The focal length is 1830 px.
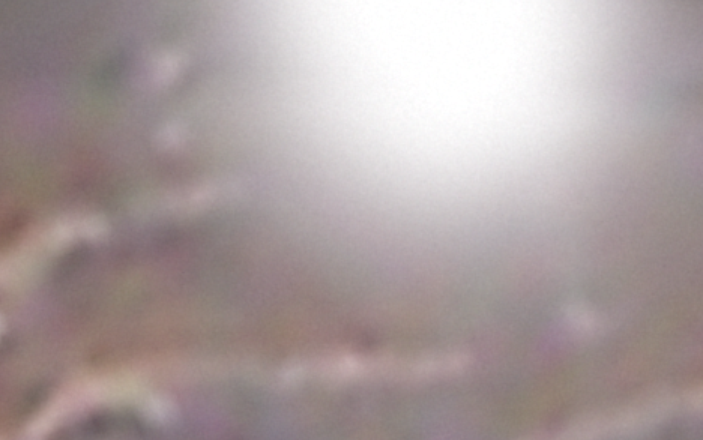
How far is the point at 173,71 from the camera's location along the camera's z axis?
0.549ft

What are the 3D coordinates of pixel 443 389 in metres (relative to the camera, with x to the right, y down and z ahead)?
(0.009, 0.017, 0.179)

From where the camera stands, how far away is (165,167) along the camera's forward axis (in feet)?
0.56

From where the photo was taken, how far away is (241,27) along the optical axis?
6.53 inches

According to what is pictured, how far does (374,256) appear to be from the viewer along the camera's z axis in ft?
0.57

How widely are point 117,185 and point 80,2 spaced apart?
18mm

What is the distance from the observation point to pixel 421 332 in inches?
6.95

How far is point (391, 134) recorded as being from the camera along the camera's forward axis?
169mm

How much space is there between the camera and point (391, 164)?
170 millimetres

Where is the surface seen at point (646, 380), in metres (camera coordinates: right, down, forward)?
(0.029, 0.016, 0.178)

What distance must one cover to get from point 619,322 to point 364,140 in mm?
31

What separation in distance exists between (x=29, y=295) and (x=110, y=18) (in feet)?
0.09

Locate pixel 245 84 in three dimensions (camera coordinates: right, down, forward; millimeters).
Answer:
(-10, -12, 168)

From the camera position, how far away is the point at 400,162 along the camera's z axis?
170mm

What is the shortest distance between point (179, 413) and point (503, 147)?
41 mm

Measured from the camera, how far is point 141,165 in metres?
0.17

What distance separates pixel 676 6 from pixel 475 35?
0.73 inches
